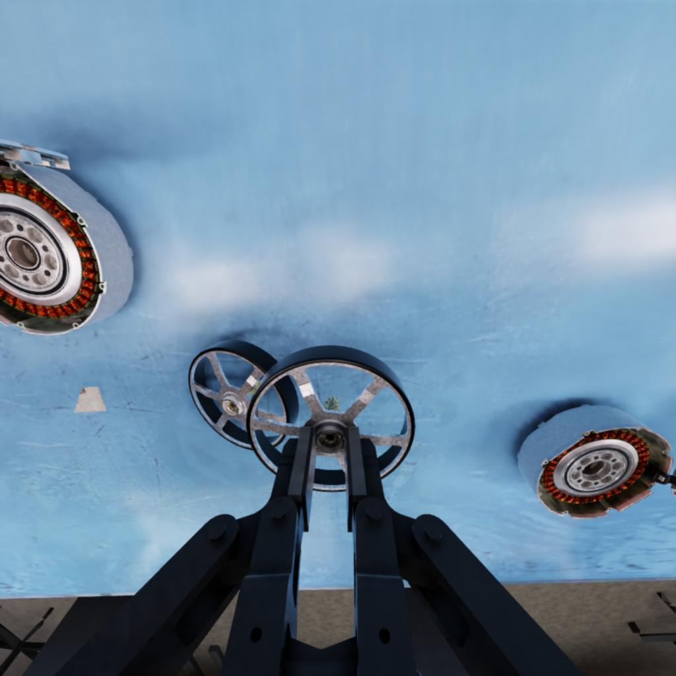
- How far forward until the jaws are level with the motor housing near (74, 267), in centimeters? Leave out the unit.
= 6.4
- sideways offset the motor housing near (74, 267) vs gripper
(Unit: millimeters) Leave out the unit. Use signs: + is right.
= -150
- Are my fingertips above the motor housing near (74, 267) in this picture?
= no
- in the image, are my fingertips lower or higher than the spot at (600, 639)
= higher
